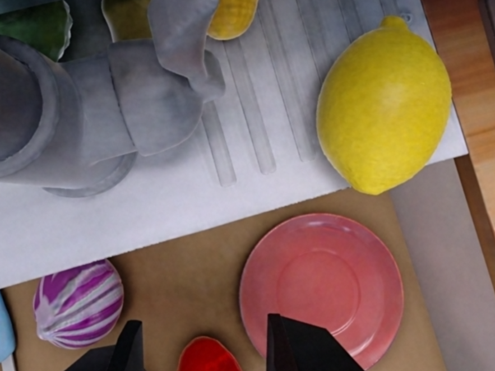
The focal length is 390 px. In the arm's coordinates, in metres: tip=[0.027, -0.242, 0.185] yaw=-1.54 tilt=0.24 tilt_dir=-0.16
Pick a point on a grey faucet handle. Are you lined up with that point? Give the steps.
Grey faucet handle: pixel (155, 78)
Going straight down, the gripper lands at: (200, 241)
Gap right in the image ≈ -0.014 m
Gap up in the image ≈ 0.068 m
Image right, in the arm's axes = (cos(yaw), sin(yaw)) = (cos(-1.54), sin(-1.54)) = (0.031, -1.000)
Image up, in the arm's axes = (-sin(yaw), cos(yaw)) = (1.000, 0.031)
Move = gap right * image right + gap up * image up = -0.014 * (0.031, -1.000) + 0.068 * (1.000, 0.031) = (0.068, 0.016) m
New position = tip + move = (0.027, -0.242) + (0.068, 0.016) = (0.095, -0.226) m
Length of the move = sqrt(0.068^2 + 0.016^2) = 0.070 m
Lined up (within 0.02 m)? 0.070 >= 0.02, so no
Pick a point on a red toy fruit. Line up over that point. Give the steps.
Red toy fruit: pixel (202, 367)
Going straight down, the gripper lands at: (200, 241)
Gap right in the image ≈ 0.001 m
Gap up in the image ≈ -0.061 m
Image right, in the arm's axes = (cos(yaw), sin(yaw)) = (cos(-1.54), sin(-1.54)) = (0.031, -1.000)
Image up, in the arm's axes = (-sin(yaw), cos(yaw)) = (1.000, 0.031)
Move = gap right * image right + gap up * image up = 0.001 * (0.031, -1.000) + (-0.061) * (1.000, 0.031) = (-0.061, -0.003) m
New position = tip + move = (0.027, -0.242) + (-0.061, -0.003) = (-0.034, -0.245) m
Length of the move = sqrt((-0.061)^2 + (-0.003)^2) = 0.061 m
Already lined up (within 0.02 m)? 0.061 >= 0.02, so no
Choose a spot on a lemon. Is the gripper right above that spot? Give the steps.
Lemon: pixel (391, 76)
Going straight down, the gripper lands at: (200, 241)
Gap right in the image ≈ 0.060 m
Gap up in the image ≈ 0.073 m
Image right, in the arm's axes = (cos(yaw), sin(yaw)) = (cos(-1.54), sin(-1.54)) = (0.031, -1.000)
Image up, in the arm's axes = (-sin(yaw), cos(yaw)) = (1.000, 0.031)
Move = gap right * image right + gap up * image up = 0.060 * (0.031, -1.000) + 0.073 * (1.000, 0.031) = (0.075, -0.058) m
New position = tip + move = (0.027, -0.242) + (0.075, -0.058) = (0.102, -0.300) m
Length of the move = sqrt(0.075^2 + (-0.058)^2) = 0.095 m
Lined up (within 0.02 m)? 0.095 >= 0.02, so no
